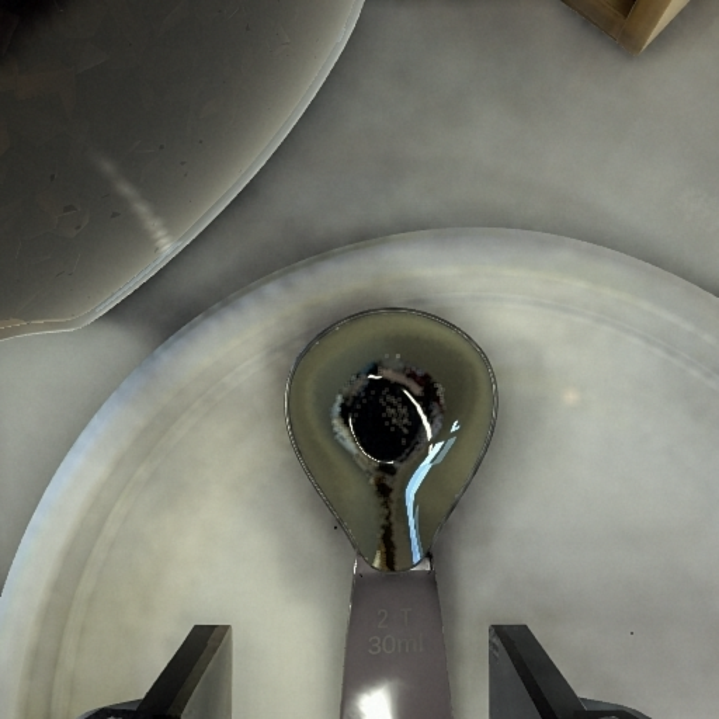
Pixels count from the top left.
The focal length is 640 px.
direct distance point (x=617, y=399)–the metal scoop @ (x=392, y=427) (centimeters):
6.0
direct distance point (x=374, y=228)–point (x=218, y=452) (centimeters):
7.6
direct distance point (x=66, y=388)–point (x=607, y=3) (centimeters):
18.9
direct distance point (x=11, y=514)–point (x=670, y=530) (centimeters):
17.2
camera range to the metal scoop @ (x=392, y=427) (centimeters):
16.7
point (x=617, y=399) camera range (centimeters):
16.9
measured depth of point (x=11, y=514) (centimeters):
17.0
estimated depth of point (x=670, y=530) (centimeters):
16.5
